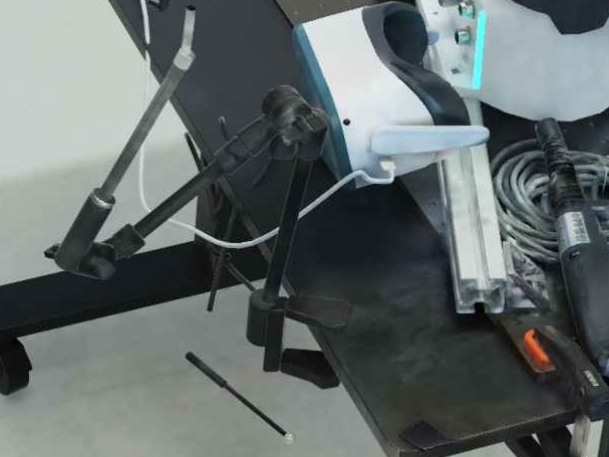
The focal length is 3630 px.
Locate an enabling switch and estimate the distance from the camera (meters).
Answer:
(593, 267), 2.956 meters

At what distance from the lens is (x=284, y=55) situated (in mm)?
3207

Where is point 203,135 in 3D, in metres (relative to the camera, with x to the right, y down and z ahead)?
(-0.087, -0.080, 3.118)

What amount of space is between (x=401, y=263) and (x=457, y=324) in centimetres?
8.3

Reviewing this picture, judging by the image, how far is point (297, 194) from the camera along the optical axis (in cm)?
287.3

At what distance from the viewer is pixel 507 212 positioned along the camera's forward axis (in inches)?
119.75

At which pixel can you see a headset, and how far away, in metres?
(384, 57), 2.972 metres

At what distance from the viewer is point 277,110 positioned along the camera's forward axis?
2794 millimetres

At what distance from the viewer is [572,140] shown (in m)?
3.138

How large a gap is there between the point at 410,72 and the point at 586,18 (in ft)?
0.582

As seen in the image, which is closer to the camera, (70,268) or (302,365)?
(70,268)

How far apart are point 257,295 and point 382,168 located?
147mm

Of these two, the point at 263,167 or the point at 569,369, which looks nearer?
the point at 569,369

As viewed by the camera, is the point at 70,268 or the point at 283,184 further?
the point at 283,184

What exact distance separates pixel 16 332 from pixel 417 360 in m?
1.050

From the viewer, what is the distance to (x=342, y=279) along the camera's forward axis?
2995 millimetres

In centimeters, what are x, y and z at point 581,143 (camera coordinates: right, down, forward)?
(23.9, -7.4, 313.5)

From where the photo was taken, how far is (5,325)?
3.891 m

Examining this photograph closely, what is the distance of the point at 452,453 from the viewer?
2873 mm
